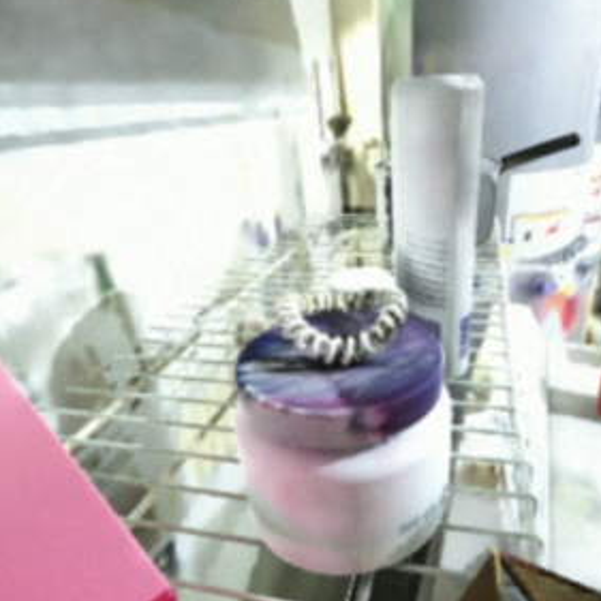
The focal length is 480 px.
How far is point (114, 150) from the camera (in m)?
0.40
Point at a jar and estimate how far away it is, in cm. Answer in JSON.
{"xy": [351, 531], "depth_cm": 19.9}
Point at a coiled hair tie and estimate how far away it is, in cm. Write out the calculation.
Location: (294, 313)
Endpoints: (282, 332), (404, 321)
Apparent size = √((404 − 282)² + (332 − 321)²) = 122 px
Physical size ≈ 5.4 cm
Depth = focal length × physical size ÷ apparent size = 480 × 5.4 ÷ 122 = 21.2 cm
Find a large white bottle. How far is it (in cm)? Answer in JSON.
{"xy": [430, 187], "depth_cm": 29.5}
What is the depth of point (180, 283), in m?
0.51
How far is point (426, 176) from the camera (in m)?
0.29
